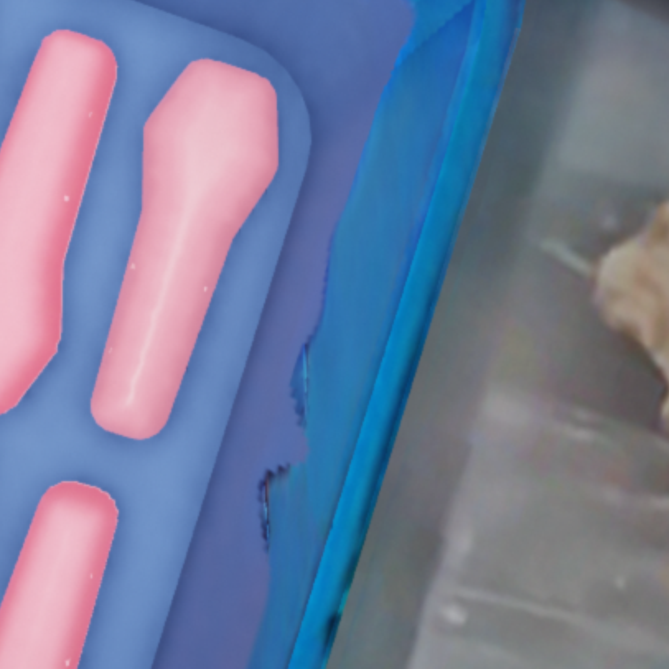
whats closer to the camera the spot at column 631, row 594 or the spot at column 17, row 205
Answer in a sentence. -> The spot at column 17, row 205 is closest.
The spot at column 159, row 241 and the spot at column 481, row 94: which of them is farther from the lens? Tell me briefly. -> The spot at column 159, row 241, I'd say.
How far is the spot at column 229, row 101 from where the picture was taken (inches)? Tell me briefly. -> 7.1 in or so.
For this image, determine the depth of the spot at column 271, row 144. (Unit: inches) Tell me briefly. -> Looks like 7.4 in.
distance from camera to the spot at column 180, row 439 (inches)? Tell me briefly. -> Roughly 7.5 in.
